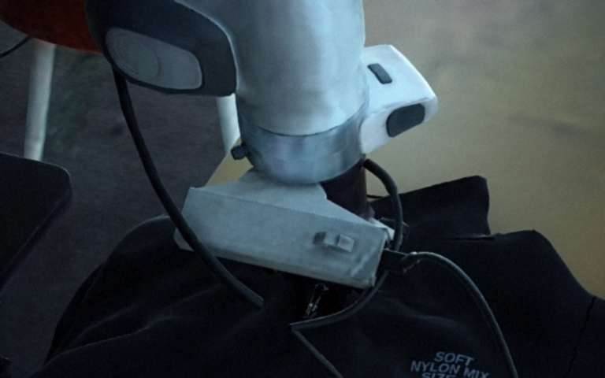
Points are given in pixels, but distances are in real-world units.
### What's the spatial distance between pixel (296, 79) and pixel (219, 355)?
That's roughly 0.28 meters.

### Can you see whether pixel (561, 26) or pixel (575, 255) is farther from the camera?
Pixel (561, 26) is more distant.

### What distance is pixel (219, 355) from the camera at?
1.11 meters or so.

